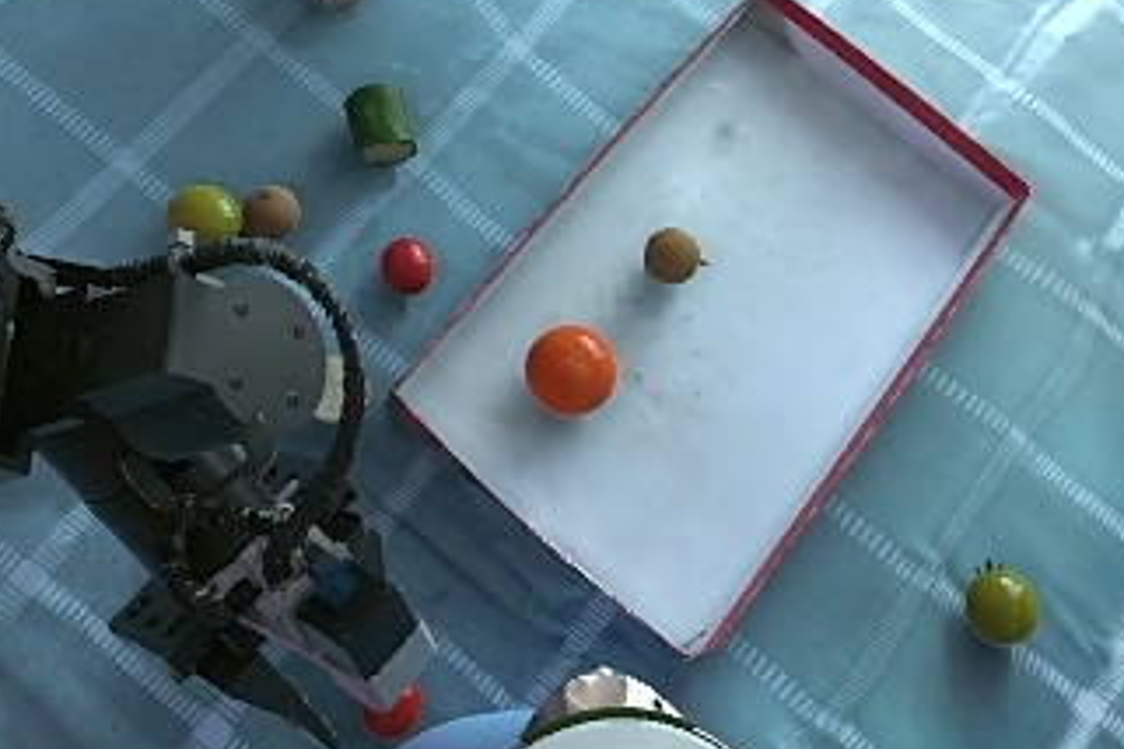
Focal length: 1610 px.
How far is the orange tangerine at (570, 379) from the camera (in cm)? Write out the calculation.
True span ≈ 4.2 cm
Edges: (570, 325), (570, 415)
Apparent span = 415 - 325 = 90 px
Depth = focal length × true span / apparent span = 1610 × 4.2 / 90 = 75.1 cm
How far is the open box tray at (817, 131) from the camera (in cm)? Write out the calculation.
True span ≈ 19.3 cm
Edges: (571, 182), (868, 433)
Apparent span = √((868 - 571)² + (433 - 182)²) = 389 px
Depth = focal length × true span / apparent span = 1610 × 19.3 / 389 = 79.9 cm
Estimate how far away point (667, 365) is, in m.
0.79
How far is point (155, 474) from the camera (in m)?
0.60
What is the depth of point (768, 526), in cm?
77.3
